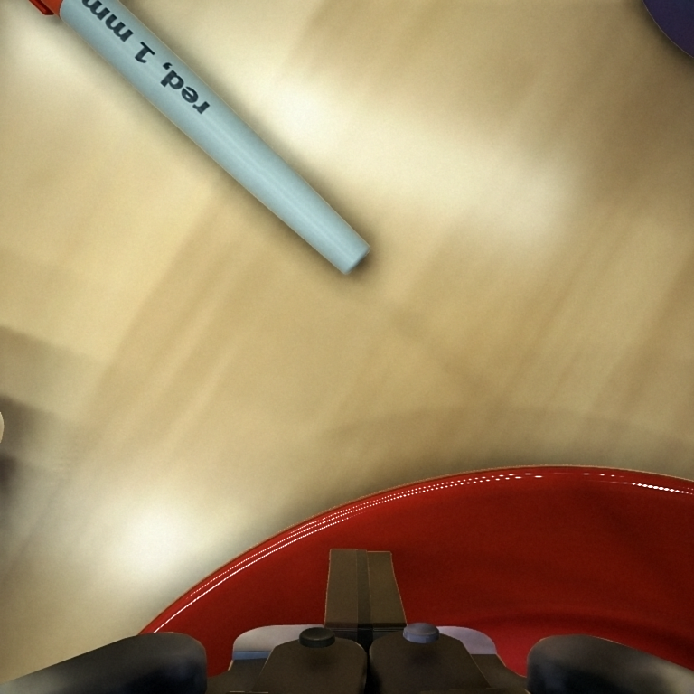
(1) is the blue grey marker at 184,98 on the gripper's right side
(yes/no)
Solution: No
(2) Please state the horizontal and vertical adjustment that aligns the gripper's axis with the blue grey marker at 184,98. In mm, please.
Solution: Left by 39 millimetres / up by 100 millimetres
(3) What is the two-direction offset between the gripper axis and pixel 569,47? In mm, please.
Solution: Right by 50 millimetres / up by 115 millimetres
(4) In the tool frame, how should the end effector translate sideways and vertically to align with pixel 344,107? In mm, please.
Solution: Left by 3 millimetres / up by 101 millimetres
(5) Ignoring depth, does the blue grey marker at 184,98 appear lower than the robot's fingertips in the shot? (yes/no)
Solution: No
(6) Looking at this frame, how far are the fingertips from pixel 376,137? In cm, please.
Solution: 10.8 centimetres
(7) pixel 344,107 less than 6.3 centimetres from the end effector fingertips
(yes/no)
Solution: No
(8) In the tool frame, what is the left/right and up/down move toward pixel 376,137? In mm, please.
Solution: Right by 4 millimetres / up by 94 millimetres
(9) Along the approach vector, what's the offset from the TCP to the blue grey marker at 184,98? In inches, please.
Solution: 1.6 inches
